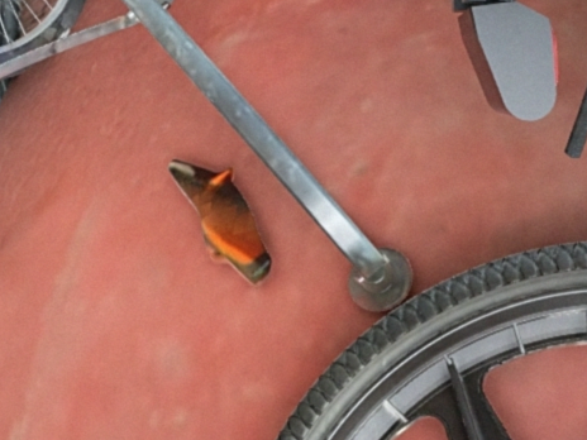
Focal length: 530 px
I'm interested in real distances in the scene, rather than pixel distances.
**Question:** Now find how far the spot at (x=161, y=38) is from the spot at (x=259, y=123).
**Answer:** 113 mm

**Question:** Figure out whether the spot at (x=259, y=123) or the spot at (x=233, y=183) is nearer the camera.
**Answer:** the spot at (x=259, y=123)

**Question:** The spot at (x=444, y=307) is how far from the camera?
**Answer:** 328 mm

